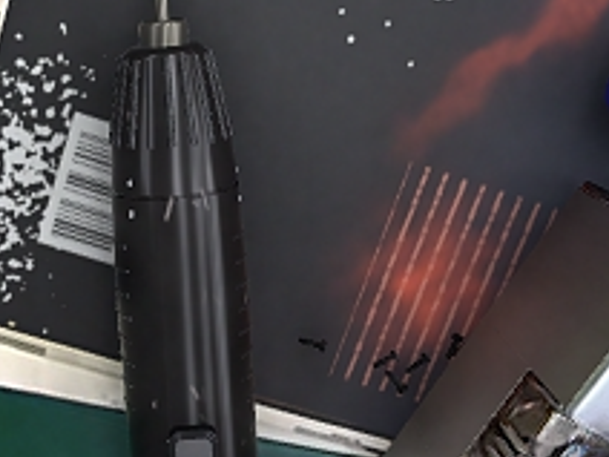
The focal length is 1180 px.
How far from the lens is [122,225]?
1.000ft

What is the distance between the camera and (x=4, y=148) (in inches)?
12.75

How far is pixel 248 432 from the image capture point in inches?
12.67

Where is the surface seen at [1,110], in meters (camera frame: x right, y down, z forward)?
(-0.084, -0.033, 0.321)

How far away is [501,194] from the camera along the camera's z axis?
1.134ft

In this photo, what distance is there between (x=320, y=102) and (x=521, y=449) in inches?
4.28

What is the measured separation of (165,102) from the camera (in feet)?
0.966

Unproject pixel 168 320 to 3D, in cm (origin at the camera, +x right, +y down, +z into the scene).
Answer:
(-3.6, 2.4, 30.4)

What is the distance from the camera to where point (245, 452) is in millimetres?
321

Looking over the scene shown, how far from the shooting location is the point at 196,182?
0.298 meters

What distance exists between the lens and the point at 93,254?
0.334 meters

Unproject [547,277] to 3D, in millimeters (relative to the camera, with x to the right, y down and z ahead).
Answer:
(64, 14, 328)

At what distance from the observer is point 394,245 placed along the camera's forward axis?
0.345 metres
